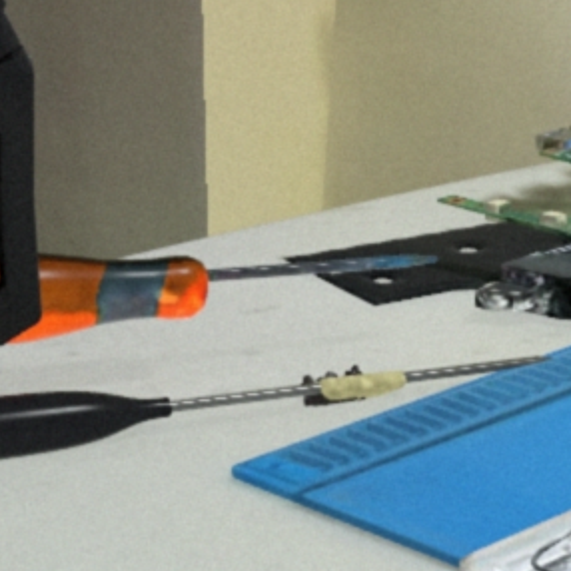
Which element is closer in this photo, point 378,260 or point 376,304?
point 378,260

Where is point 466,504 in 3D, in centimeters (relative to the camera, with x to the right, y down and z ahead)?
(4.3, 5.2, 55.9)

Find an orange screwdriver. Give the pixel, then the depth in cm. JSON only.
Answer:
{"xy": [168, 288], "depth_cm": 63.3}

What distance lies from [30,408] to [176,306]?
60mm

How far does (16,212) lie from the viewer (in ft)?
1.963

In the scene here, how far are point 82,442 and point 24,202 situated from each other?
0.063 metres

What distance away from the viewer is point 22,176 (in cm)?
59.3

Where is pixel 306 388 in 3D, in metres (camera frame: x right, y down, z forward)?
(0.006, 0.027, 0.626)

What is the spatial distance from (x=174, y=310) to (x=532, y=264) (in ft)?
0.405

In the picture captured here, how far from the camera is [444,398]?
2.044 ft

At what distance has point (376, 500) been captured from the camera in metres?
0.562

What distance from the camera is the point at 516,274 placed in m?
0.700

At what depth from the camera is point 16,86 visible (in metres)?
0.576

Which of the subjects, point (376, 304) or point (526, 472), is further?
point (376, 304)

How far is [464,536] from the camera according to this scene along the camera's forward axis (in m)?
0.541

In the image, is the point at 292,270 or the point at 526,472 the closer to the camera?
the point at 526,472

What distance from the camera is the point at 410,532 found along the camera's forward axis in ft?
1.782
